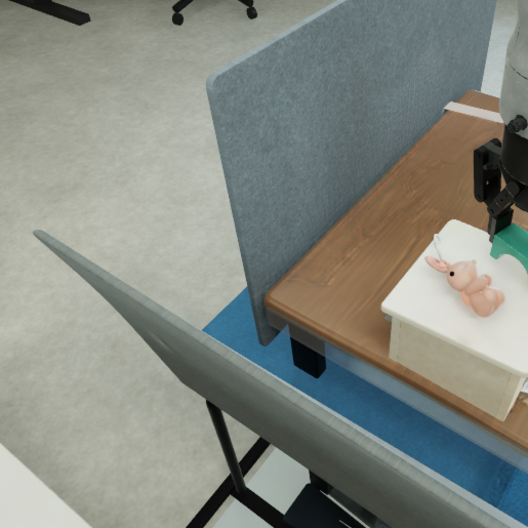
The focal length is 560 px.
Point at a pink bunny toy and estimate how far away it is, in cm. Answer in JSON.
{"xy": [480, 297], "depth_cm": 50.2}
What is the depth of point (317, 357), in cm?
78.6
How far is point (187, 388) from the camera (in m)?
1.35
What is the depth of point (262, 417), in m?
0.69
